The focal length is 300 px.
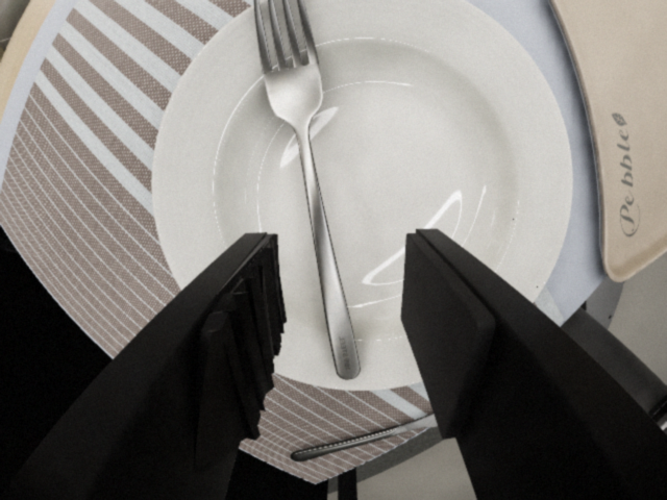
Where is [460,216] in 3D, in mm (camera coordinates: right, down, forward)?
(68, -18, 148)

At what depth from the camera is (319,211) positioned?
0.390ft

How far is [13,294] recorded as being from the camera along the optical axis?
63.3 cm

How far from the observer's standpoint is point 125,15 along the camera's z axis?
116mm

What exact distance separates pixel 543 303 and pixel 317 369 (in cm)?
16.8

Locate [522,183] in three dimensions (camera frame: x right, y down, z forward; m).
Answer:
(0.093, -0.033, 0.124)

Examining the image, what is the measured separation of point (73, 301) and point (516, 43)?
35.2 cm

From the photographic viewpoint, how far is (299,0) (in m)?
0.090

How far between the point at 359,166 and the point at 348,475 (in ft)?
4.443

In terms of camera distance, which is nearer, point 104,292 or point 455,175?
point 455,175

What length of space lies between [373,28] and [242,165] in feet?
0.288

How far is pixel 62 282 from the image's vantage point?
182mm

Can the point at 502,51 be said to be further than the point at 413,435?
No

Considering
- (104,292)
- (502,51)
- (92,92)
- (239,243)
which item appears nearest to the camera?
(239,243)

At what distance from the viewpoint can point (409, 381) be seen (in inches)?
6.05

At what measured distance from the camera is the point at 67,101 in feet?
0.438

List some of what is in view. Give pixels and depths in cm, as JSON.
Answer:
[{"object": "silver fork", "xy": [288, 99], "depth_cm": 11.2}, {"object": "silver steak knife", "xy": [412, 425], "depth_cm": 21.4}]

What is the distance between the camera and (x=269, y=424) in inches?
8.74
